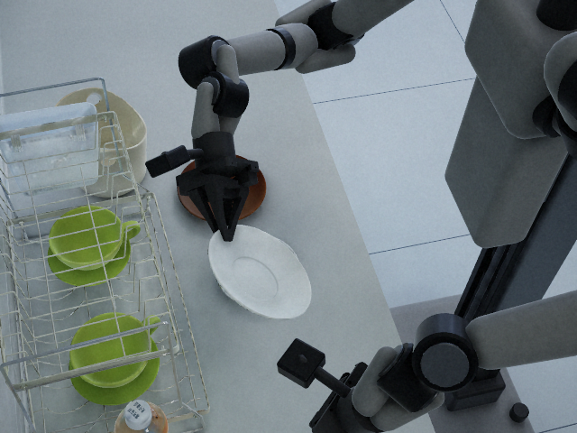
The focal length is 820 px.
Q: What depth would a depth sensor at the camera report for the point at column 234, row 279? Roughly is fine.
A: 106 cm
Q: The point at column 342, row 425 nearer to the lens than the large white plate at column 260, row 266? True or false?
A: True
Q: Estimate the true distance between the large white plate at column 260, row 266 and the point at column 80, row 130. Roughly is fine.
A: 33 cm
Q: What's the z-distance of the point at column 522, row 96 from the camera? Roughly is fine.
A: 102 cm
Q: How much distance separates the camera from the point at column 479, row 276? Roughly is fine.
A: 163 cm
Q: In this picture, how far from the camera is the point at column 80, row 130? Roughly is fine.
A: 117 cm
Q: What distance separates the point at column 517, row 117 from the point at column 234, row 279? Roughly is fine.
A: 42 cm
